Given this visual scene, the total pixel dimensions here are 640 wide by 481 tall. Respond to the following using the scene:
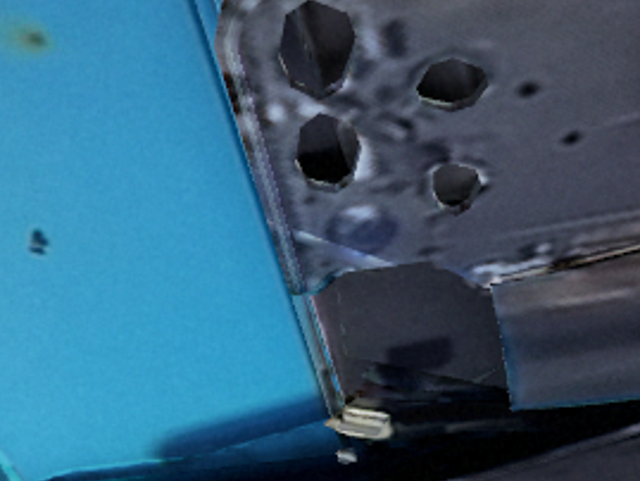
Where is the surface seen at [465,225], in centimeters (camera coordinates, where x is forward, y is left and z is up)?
(10.8, -1.8, 0.2)

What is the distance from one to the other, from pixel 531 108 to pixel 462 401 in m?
0.063

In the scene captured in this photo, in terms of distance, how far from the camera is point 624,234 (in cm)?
11.1

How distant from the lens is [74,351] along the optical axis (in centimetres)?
15.1

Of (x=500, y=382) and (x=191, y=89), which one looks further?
(x=500, y=382)

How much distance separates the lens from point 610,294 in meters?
0.114

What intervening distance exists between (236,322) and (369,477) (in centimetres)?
4.4

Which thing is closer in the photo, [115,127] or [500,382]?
[115,127]

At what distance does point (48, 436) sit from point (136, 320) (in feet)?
0.133

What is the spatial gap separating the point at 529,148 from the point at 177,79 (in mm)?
46

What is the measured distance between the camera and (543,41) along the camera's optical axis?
8.8 centimetres

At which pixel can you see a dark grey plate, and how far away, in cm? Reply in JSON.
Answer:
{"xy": [605, 58], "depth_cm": 9.0}

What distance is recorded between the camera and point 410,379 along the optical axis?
5.72 inches

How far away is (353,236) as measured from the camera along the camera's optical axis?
0.355 feet

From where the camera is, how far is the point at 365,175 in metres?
0.101

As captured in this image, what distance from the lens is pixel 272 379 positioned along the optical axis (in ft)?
0.517

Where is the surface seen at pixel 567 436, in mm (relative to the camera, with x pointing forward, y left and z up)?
(165, -47, -37)
